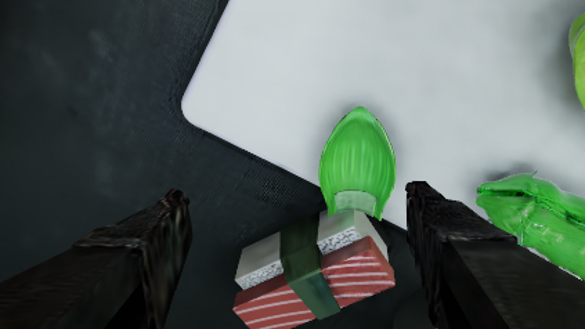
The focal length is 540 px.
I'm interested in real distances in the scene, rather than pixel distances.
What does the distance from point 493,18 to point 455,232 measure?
141 mm

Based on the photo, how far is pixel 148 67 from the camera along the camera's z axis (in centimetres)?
24.2

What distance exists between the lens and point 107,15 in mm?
232

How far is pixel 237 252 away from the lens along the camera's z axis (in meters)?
0.290

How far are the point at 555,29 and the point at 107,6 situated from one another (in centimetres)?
18.1

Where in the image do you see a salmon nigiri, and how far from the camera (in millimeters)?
[347, 259], 239 millimeters

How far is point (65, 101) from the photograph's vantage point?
9.99 inches

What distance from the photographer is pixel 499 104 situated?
0.227 m

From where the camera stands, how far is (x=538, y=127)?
0.230 metres

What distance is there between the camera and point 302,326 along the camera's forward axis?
31.4 centimetres

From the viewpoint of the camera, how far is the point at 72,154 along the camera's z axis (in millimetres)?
268

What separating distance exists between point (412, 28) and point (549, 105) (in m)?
0.069

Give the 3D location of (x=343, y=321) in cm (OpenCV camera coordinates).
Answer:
(3.0, 9.0, 31.0)

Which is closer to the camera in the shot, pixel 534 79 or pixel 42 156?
pixel 534 79

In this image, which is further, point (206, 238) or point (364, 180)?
point (206, 238)

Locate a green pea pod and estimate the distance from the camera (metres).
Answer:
(520,188), 0.225 metres

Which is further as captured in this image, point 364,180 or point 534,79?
point 364,180

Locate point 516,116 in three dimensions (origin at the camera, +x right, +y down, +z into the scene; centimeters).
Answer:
(9.7, -2.1, 22.9)

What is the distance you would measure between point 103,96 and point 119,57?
0.069 feet
